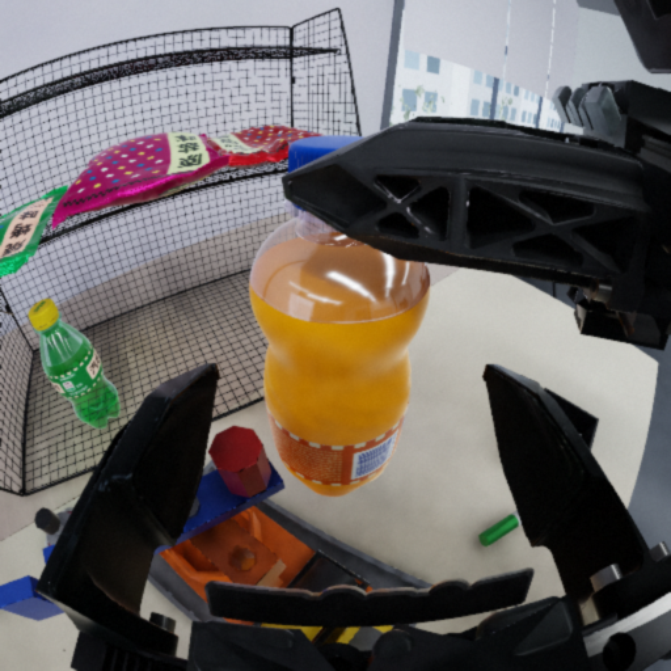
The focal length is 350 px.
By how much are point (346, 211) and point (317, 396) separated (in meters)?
0.06

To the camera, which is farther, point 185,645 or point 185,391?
point 185,645

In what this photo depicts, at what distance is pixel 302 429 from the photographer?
11.8cm

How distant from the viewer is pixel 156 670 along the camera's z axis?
36 millimetres

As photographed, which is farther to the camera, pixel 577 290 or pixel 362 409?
pixel 362 409

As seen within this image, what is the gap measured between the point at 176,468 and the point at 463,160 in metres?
0.09

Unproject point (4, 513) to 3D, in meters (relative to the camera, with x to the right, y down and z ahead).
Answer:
(-0.364, 0.195, 0.220)

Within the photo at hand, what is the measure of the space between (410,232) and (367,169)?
0.01 meters

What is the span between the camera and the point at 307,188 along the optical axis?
74 millimetres

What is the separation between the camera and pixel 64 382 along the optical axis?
0.26 meters

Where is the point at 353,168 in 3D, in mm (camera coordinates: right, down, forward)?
(3, -32, 62)

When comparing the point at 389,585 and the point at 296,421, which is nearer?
the point at 296,421

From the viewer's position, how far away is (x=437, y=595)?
1.15 inches

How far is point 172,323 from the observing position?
1.537 ft

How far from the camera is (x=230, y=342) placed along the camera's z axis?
0.44 metres

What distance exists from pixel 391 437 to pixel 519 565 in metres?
0.23

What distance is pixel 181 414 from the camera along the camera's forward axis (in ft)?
0.24
